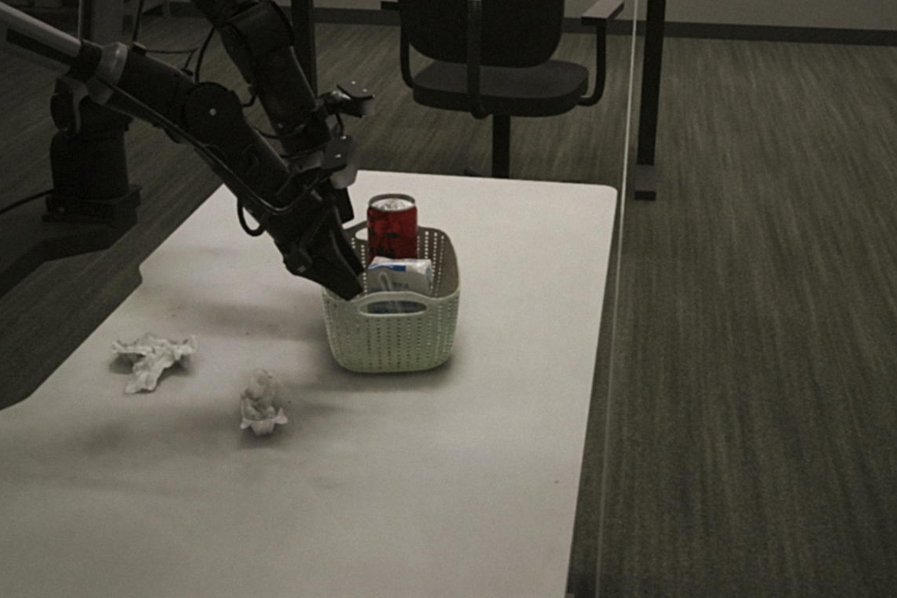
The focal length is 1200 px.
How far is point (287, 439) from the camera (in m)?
1.161
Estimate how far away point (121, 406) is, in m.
1.212
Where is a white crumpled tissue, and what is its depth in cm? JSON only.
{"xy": [150, 373], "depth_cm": 125.3}
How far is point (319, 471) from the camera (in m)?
1.112
